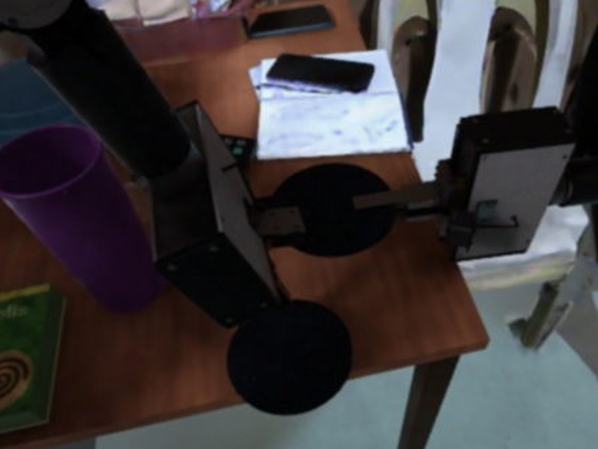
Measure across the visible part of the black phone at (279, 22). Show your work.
Actual size ≈ 14.3 cm
Edges: (250, 27), (329, 14)
Size in the image = √((329 - 250)² + (27 - 14)²) = 80 px
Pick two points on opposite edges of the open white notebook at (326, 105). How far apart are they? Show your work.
Actual size ≈ 20.9 cm
Edges: (260, 111), (403, 99)
Size in the image = √((403 - 260)² + (111 - 99)²) = 144 px
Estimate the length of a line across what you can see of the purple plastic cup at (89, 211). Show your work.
Actual size ≈ 8.5 cm
Edges: (49, 250), (121, 182)
Size in the image = √((121 - 49)² + (250 - 182)²) = 99 px
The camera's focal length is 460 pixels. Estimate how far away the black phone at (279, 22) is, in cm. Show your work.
Distance from the camera = focal length × actual size / size in the image = 460 × 14.3 / 80 = 82.2 cm
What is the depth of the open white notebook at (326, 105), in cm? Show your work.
Distance from the camera = focal length × actual size / size in the image = 460 × 20.9 / 144 = 66.8 cm
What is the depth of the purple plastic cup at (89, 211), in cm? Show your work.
Distance from the camera = focal length × actual size / size in the image = 460 × 8.5 / 99 = 39.5 cm
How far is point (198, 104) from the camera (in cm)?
32.9
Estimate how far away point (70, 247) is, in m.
0.389
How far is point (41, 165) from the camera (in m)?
0.403
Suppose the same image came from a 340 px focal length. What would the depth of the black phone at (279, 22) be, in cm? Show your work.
Distance from the camera = focal length × actual size / size in the image = 340 × 14.3 / 80 = 60.8 cm
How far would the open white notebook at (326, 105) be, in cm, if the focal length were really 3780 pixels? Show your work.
Distance from the camera = focal length × actual size / size in the image = 3780 × 20.9 / 144 = 548.6 cm
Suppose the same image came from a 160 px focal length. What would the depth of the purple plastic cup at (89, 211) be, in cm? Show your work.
Distance from the camera = focal length × actual size / size in the image = 160 × 8.5 / 99 = 13.7 cm
